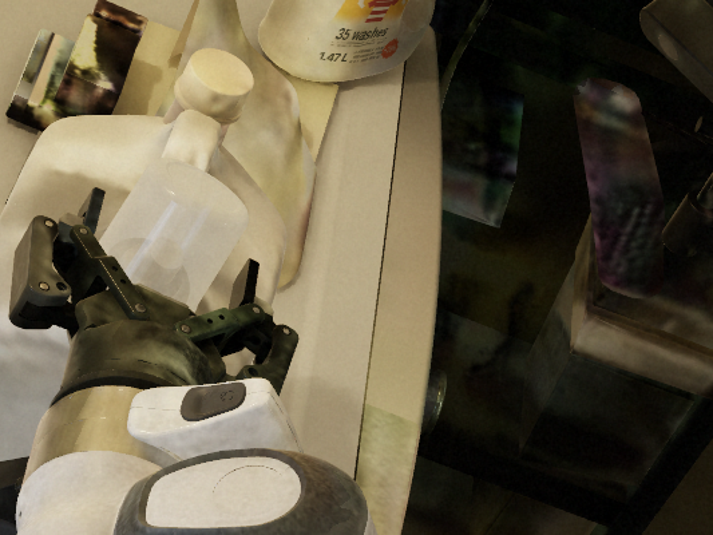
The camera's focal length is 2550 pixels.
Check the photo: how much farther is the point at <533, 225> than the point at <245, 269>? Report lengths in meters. 1.61 meters
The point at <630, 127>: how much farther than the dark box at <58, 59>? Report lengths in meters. 0.76 meters
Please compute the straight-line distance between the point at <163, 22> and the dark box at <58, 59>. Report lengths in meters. 0.15 meters
